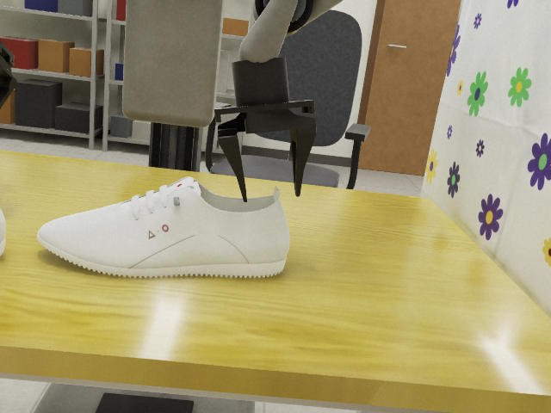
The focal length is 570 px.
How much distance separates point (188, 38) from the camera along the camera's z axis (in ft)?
3.30

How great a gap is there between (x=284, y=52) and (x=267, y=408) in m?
1.44

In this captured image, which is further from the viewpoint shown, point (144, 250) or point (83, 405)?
point (83, 405)

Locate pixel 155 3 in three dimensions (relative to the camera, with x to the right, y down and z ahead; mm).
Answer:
(-210, -354, 989)

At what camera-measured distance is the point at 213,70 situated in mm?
1032

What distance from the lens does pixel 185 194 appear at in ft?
1.92

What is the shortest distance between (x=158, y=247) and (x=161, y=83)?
534mm

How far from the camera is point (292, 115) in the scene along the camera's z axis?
22.54 inches

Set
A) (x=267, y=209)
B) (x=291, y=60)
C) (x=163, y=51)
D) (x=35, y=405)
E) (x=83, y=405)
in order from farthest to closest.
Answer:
(x=291, y=60), (x=35, y=405), (x=83, y=405), (x=163, y=51), (x=267, y=209)

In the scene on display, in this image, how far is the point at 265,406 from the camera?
158.1 cm

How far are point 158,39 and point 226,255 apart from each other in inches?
22.22

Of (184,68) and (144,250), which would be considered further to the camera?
(184,68)

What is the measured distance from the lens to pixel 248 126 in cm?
56.7

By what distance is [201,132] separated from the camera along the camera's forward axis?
4.052 feet

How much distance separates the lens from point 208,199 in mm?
630

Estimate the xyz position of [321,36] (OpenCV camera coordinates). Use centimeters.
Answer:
(18.9, -69.7, 231.9)

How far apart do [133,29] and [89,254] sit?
1.871 feet
